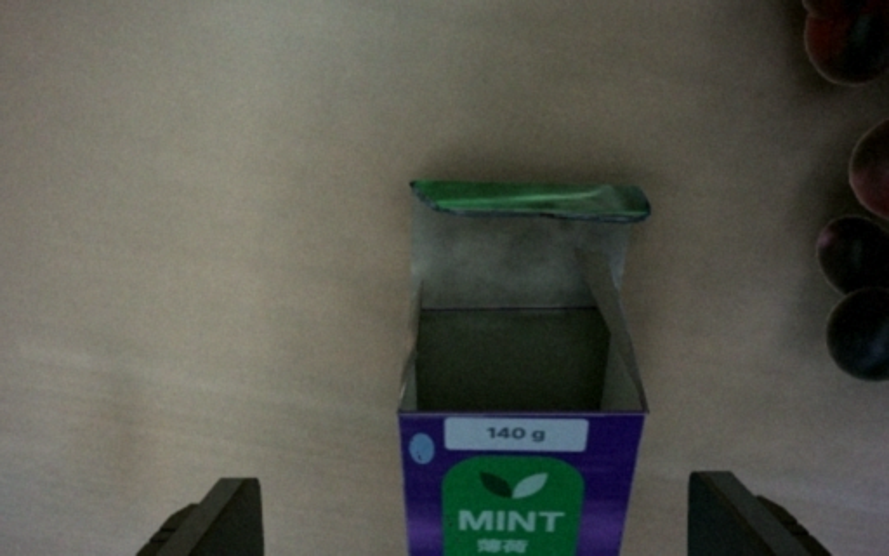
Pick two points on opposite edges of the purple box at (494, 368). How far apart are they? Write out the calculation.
Physical span ≈ 5.3 cm
Endpoints: (403, 368), (638, 370)
Span in pixels = √((638 − 403)² + (370 − 368)²) = 235 px
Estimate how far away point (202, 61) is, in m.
0.159
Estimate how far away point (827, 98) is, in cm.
15.8
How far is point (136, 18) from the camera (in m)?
0.154
